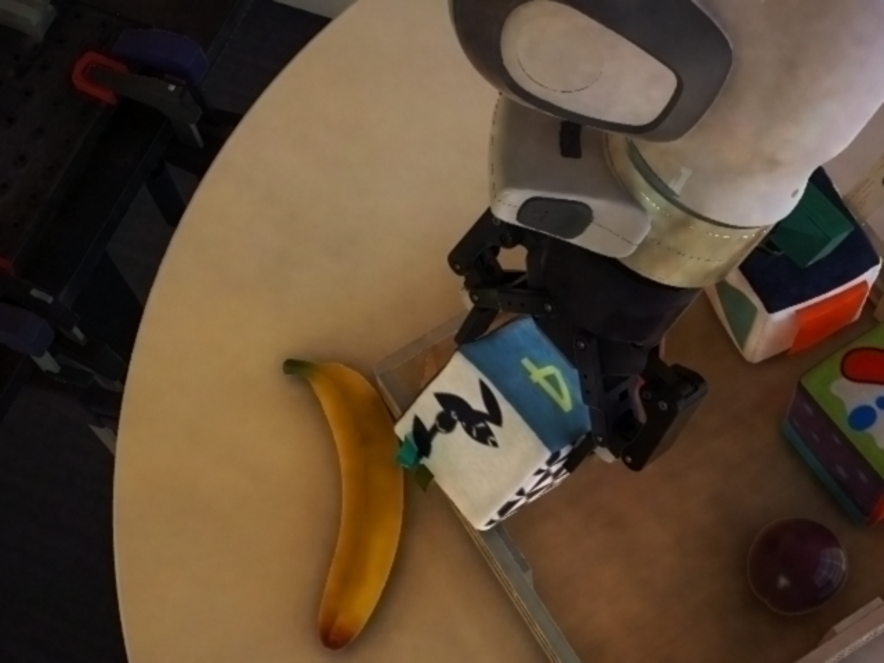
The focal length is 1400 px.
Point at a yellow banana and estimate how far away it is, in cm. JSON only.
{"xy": [375, 547], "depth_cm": 81.0}
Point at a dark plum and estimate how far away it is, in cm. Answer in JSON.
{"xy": [811, 564], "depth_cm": 76.8}
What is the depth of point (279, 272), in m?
0.926
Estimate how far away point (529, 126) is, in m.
0.612
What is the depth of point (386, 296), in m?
0.913
